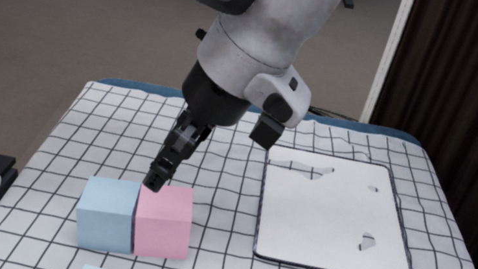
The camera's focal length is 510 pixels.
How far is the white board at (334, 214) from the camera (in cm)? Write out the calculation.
Physical size ≈ 23.1 cm
Edges: (259, 200), (402, 228)
Apparent size = √((402 - 259)² + (228 - 200)²) = 146 px
Depth = focal length · physical size / apparent size = 510 · 23.1 / 146 = 80.7 cm
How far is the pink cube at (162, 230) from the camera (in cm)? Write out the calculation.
Physical size ≈ 9.8 cm
Edges: (160, 257), (166, 185)
Apparent size = √((166 - 160)² + (257 - 185)²) = 72 px
Depth = focal length · physical size / apparent size = 510 · 9.8 / 72 = 69.4 cm
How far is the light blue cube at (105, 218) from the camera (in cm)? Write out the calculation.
Physical size ≈ 9.7 cm
Edges: (101, 250), (111, 178)
Apparent size = √((111 - 101)² + (250 - 178)²) = 73 px
Depth = focal length · physical size / apparent size = 510 · 9.7 / 73 = 67.8 cm
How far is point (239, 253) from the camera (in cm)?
71.5
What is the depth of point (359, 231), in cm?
78.5
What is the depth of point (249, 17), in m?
0.463
